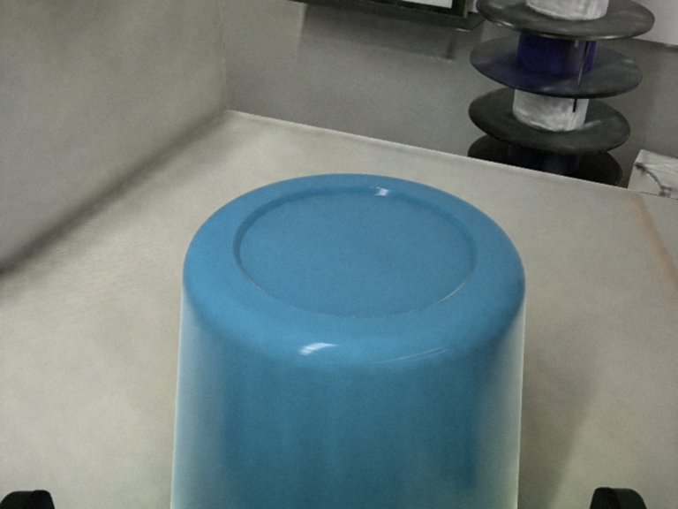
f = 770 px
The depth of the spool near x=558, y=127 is 38 inches.
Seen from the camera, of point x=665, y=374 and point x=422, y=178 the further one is point x=422, y=178.
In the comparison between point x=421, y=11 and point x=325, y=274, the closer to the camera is point x=325, y=274.
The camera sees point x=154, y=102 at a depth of 13 inches.
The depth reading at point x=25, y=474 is 8 inches.
